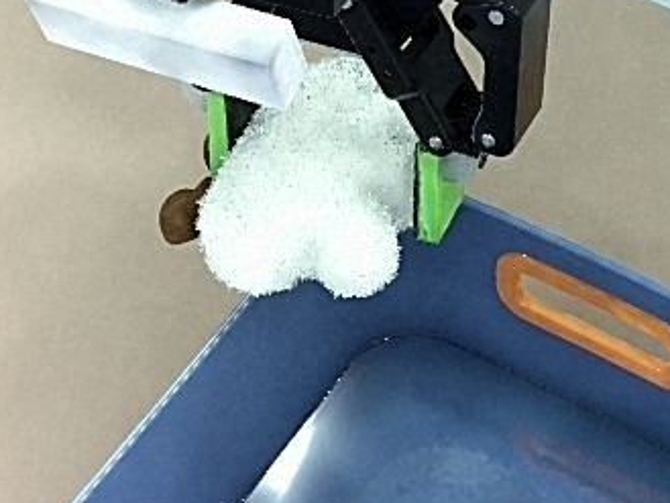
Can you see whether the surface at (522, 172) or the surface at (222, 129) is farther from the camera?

The surface at (522, 172)

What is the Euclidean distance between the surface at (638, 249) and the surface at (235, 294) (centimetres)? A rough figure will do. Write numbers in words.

Sixteen centimetres

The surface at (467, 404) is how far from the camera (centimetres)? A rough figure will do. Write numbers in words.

Eighty-five centimetres

